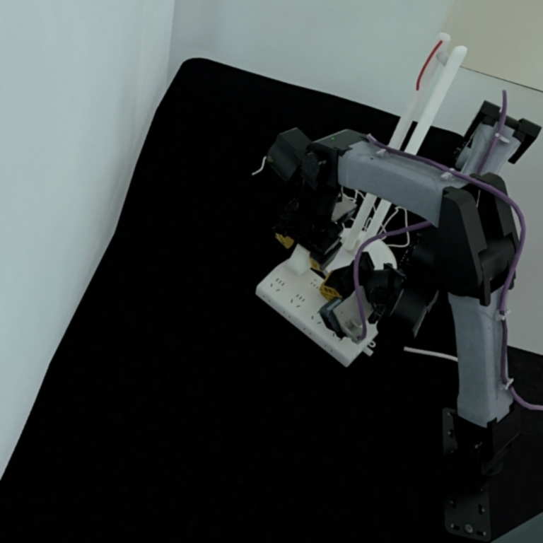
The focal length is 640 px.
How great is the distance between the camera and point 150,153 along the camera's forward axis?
4.187 feet

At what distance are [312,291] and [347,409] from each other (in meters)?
0.207

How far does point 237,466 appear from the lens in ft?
2.977

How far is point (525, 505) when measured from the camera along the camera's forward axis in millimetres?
1223

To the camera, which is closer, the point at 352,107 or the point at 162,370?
the point at 162,370

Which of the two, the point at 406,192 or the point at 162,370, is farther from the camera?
the point at 162,370

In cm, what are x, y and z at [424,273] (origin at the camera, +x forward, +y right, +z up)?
(93.2, 22.4, -0.4)

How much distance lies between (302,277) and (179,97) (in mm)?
558

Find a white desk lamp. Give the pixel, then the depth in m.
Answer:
(407, 119), 0.971 m

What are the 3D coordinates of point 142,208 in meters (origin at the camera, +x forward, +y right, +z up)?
(1.179, -0.238, 0.117)

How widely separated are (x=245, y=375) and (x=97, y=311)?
0.258 m

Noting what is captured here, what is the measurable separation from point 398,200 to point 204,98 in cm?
74.5

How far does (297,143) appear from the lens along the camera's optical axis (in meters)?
0.951

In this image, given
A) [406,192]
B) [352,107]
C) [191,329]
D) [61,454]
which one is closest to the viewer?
[406,192]

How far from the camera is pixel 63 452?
86.7 cm

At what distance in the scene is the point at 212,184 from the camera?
4.123 ft

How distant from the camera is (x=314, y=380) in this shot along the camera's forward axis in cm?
102.4

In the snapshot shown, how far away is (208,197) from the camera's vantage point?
48.51 inches
